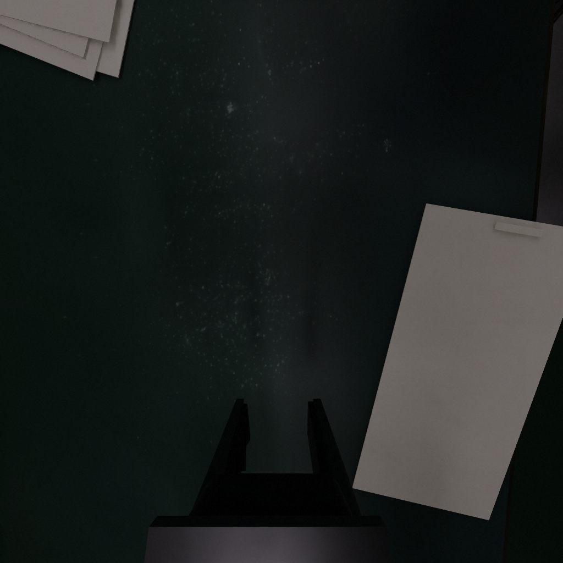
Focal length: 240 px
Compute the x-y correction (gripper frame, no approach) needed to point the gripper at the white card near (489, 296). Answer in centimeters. right by 13.6 centimeters; up by 5.9 centimeters
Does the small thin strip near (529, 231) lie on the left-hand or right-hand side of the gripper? right
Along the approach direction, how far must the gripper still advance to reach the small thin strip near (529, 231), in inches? 1.2 inches
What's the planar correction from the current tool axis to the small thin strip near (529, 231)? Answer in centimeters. right by 15.3 centimeters; up by 10.0 centimeters
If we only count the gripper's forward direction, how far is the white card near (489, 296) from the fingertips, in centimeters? 3.5 centimeters
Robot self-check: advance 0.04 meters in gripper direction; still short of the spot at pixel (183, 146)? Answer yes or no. yes
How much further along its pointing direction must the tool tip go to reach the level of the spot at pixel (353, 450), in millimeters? 47 millimeters
